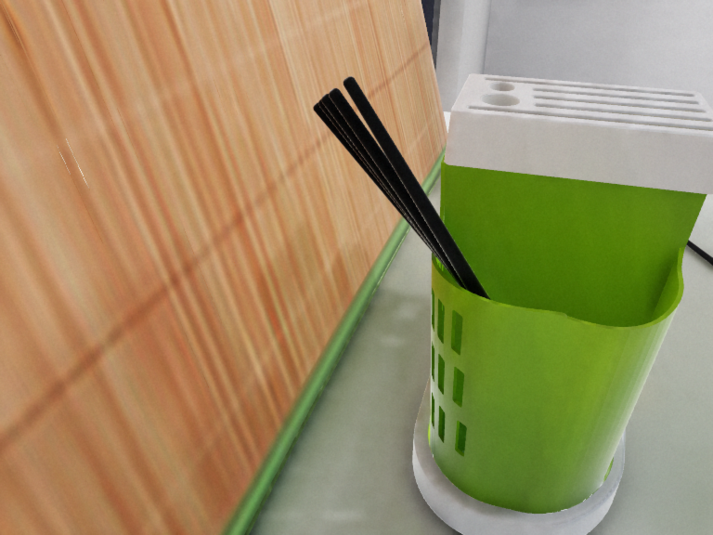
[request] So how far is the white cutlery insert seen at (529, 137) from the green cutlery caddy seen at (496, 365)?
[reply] 4.1 inches.
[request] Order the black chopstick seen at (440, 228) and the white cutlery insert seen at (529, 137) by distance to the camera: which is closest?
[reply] The black chopstick.
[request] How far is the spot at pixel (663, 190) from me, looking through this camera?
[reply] 11.0 inches.
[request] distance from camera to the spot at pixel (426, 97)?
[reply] 27.1 inches.
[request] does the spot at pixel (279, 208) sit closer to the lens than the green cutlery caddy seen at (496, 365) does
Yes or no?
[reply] No.
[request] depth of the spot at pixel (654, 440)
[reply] 14.7 inches.
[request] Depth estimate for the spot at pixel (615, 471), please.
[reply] 12.8 inches.
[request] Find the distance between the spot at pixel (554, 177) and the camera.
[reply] 11.4 inches.
